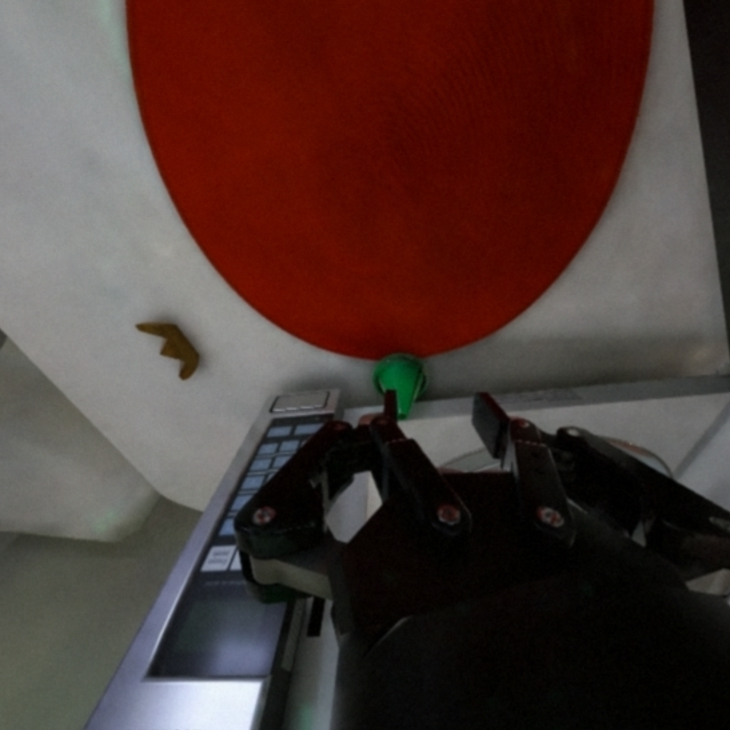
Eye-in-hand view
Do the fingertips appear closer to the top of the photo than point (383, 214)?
no
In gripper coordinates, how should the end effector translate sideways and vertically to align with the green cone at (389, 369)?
left: 30 millimeters, then down: 28 millimeters
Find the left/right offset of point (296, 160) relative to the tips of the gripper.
left: 104 millimeters
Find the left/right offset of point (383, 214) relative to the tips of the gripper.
left: 35 millimeters
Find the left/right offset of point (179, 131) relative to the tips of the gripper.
left: 191 millimeters
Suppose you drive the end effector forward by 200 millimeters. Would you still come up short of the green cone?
no
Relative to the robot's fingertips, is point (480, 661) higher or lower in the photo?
lower
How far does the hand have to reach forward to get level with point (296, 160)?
approximately 108 millimeters
